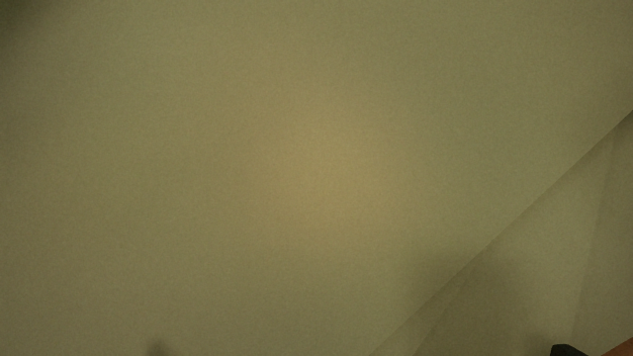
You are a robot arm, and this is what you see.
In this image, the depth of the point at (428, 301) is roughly 14.8 cm.
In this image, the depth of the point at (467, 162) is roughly 15.6 cm.
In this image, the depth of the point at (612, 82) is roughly 16.3 cm.
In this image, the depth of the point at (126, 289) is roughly 14.7 cm.
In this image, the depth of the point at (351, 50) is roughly 16.6 cm.
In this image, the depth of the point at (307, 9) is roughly 17.0 cm.
